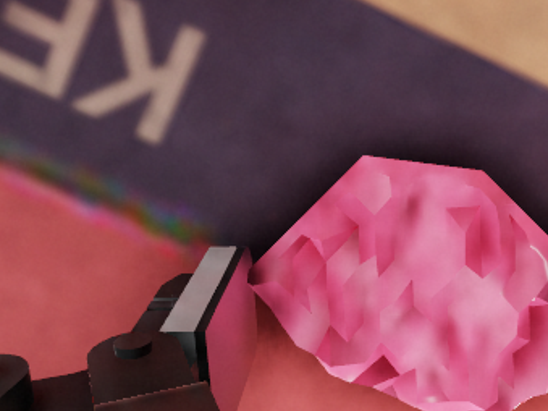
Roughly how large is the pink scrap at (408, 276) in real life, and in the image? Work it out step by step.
Actual span ≈ 5.4 cm
Opposite edges: (325, 193), (529, 398)
Span in the image = √((529 - 325)² + (398 - 193)²) = 289 px
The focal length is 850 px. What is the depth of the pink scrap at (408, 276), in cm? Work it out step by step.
Distance from the camera = focal length × actual span / span in the image = 850 × 5.4 / 289 = 15.9 cm
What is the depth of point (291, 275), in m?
0.151
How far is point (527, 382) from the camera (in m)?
0.157
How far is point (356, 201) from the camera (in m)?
0.145
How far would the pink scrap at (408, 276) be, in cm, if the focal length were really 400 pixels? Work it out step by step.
Distance from the camera = focal length × actual span / span in the image = 400 × 5.4 / 289 = 7.5 cm
